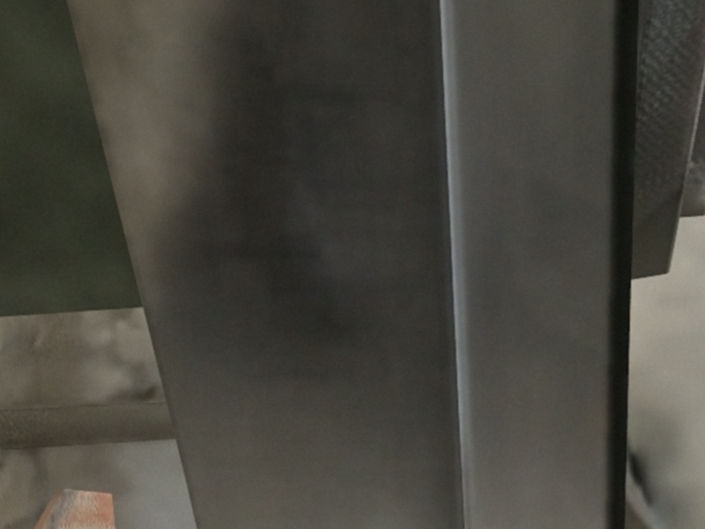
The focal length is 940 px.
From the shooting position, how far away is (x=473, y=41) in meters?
0.100

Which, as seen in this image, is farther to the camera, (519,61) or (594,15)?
(519,61)

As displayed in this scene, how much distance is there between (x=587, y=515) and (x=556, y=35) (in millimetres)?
22

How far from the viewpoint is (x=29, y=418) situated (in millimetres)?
1791

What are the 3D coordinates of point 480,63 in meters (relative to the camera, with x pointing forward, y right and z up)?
(0.092, 0.012, 0.019)

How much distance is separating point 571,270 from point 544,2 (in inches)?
0.53

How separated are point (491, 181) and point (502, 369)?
0.056 feet

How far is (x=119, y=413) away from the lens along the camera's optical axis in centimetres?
184.6

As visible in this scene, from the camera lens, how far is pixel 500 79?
0.072 metres

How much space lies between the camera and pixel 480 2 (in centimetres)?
8.8

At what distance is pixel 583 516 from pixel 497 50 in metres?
0.041

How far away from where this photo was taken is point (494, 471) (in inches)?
4.21

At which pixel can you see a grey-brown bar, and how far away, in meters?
(30, 423), 1.790 meters

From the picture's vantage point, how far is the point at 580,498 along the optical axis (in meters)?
0.043

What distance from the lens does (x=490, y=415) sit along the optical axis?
0.107 m

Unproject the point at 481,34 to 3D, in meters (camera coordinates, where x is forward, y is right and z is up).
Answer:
(0.088, 0.012, 0.021)
